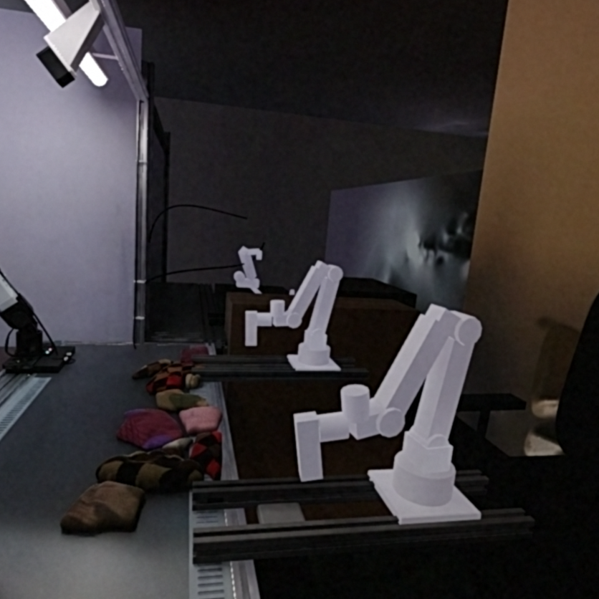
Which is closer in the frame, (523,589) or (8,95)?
(523,589)

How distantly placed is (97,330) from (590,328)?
1.48 metres

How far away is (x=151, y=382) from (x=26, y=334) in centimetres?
38.2

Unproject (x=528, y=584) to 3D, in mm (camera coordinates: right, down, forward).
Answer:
(471, 588, 976)

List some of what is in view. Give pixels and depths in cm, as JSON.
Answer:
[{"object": "pink sock", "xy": [192, 424], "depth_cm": 89.6}, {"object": "folded brown sock", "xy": [114, 505], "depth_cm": 62.3}, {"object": "plum ankle sock", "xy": [158, 428], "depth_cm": 88.2}]

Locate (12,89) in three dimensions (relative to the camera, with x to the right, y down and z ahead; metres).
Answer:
(-0.808, -0.589, 1.284)

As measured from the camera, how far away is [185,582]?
1.764ft

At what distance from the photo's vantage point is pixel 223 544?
0.57 meters

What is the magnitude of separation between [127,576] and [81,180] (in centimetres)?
116.1

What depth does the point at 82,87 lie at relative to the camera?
132.2 centimetres

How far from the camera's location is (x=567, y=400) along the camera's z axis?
1403 millimetres

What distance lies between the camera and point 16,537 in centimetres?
58.2

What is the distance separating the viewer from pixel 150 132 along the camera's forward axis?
1452 mm

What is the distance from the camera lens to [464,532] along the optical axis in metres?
0.66

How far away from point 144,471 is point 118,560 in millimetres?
153

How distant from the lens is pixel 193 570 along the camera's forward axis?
1.826ft

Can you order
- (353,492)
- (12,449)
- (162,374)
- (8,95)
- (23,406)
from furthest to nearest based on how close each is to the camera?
(8,95)
(162,374)
(23,406)
(12,449)
(353,492)

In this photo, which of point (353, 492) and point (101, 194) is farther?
point (101, 194)
